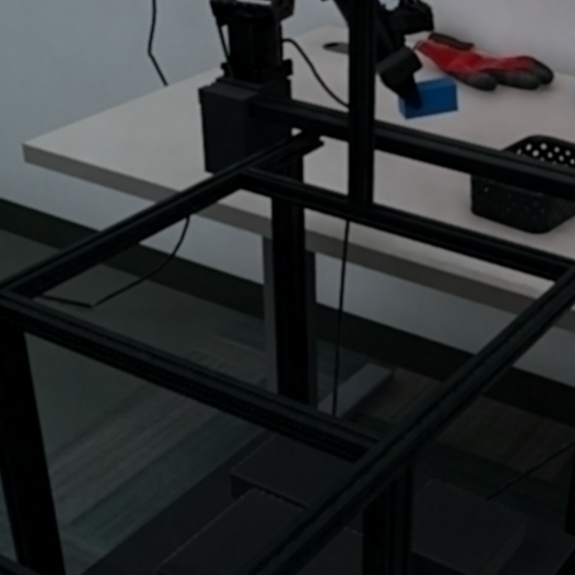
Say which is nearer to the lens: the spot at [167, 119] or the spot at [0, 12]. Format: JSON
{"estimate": "spot at [167, 119]"}

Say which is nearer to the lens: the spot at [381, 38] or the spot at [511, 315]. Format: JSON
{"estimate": "spot at [381, 38]"}

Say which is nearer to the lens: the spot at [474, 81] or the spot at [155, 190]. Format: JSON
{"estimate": "spot at [155, 190]"}

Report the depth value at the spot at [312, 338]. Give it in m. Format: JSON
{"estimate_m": 2.23}

